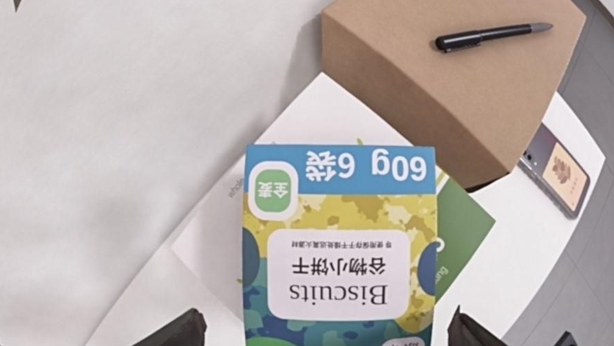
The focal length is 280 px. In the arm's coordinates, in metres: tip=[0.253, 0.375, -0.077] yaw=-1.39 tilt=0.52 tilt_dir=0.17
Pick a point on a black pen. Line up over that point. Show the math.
Black pen: at (460, 38)
Spot straight below the gripper: (326, 325)
Offset right in the picture ≈ 0.089 m
Offset up in the picture ≈ 0.166 m
Picture right, in the arm's axes = (cos(yaw), sin(yaw)) = (cos(-1.39), sin(-1.39)) = (0.180, -0.984)
Picture up, in the arm's axes = (-sin(yaw), cos(yaw)) = (0.984, 0.180)
Move = offset right · picture right + offset up · picture up = 0.089 · (0.180, -0.984) + 0.166 · (0.984, 0.180) = (0.179, -0.058) m
Target = tip + move = (0.253, 0.375) + (0.179, -0.058) = (0.432, 0.317) m
Length of the move = √(0.179² + (-0.058)²) = 0.188 m
Already lined up (within 0.02 m)? 0.188 ≥ 0.02, so no
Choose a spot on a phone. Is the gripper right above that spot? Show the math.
Phone: at (566, 185)
Spot straight below the gripper: (326, 325)
Offset right in the picture ≈ 0.326 m
Offset up in the picture ≈ 0.077 m
Picture right, in the arm's axes = (cos(yaw), sin(yaw)) = (cos(-1.39), sin(-1.39)) = (0.180, -0.984)
Picture up, in the arm's axes = (-sin(yaw), cos(yaw)) = (0.984, 0.180)
Move = offset right · picture right + offset up · picture up = 0.326 · (0.180, -0.984) + 0.077 · (0.984, 0.180) = (0.134, -0.307) m
Target = tip + move = (0.253, 0.375) + (0.134, -0.307) = (0.387, 0.068) m
Length of the move = √(0.134² + (-0.307)²) = 0.335 m
Lined up (within 0.02 m)? 0.335 ≥ 0.02, so no
